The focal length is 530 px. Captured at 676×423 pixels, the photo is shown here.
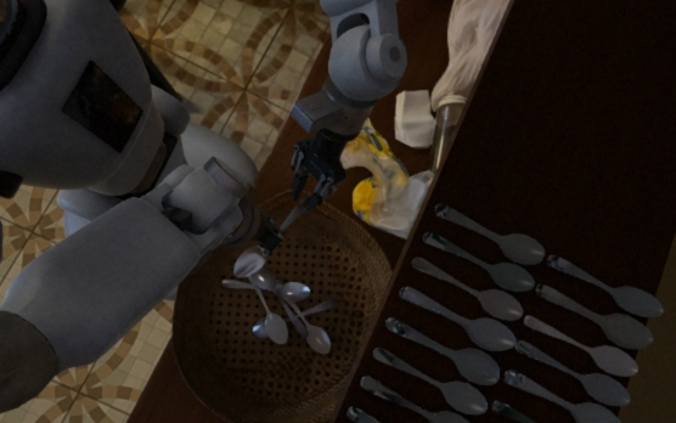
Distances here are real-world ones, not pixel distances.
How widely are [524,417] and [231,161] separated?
1.17 metres

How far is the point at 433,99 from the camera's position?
4.057 ft

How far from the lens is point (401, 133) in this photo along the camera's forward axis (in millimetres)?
1232

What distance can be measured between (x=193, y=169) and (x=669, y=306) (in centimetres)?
202.1

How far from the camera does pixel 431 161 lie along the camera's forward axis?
119.9cm

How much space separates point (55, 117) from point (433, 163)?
78.3 cm

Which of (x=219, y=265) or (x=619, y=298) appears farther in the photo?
(x=219, y=265)

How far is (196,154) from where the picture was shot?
5.511 ft

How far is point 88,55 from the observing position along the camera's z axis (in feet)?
2.06

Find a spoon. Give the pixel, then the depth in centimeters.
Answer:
(457, 398), 83.1 centimeters

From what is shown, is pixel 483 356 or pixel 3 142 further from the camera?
pixel 483 356

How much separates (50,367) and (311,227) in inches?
30.69

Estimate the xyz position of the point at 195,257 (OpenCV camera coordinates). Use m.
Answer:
(-0.146, 0.047, 0.551)

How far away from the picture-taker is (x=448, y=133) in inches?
46.70

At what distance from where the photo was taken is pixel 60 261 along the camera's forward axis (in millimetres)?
457

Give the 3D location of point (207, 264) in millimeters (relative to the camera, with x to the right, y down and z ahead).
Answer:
(-276, 112, 1137)

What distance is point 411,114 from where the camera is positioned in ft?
4.05

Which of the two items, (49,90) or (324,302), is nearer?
(49,90)
